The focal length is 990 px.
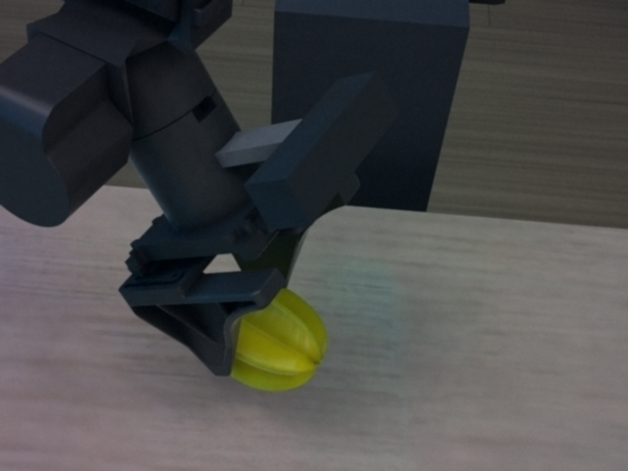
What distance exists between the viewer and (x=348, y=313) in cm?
69.1

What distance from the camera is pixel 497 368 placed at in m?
0.672

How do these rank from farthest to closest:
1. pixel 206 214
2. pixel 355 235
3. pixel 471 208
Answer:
pixel 471 208 > pixel 355 235 > pixel 206 214

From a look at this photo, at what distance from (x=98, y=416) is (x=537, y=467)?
0.283 meters

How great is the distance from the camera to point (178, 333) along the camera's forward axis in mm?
557

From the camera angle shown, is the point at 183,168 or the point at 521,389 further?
the point at 521,389

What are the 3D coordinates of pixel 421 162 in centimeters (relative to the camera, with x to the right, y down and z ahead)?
(9.0, -6.1, 82.5)

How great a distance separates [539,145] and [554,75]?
193 mm

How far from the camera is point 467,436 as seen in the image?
641 millimetres

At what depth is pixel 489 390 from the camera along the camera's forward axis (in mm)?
661

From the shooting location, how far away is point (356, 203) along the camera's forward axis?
2.870 ft

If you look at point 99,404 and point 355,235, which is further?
point 355,235

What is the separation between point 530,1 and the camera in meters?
2.047

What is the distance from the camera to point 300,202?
1.394ft

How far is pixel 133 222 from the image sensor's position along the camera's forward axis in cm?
72.8

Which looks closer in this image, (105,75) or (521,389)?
(105,75)

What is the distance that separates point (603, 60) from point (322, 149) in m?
1.647

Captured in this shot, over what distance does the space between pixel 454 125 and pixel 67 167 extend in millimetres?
1467

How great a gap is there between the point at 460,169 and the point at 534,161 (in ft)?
0.457

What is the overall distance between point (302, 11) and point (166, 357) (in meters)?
0.261

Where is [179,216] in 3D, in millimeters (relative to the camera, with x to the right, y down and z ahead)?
(-68, -9, 502)

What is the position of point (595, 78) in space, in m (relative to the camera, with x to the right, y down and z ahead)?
(0.547, -0.304, 1.921)

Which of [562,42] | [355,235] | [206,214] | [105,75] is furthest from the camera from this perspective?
[562,42]
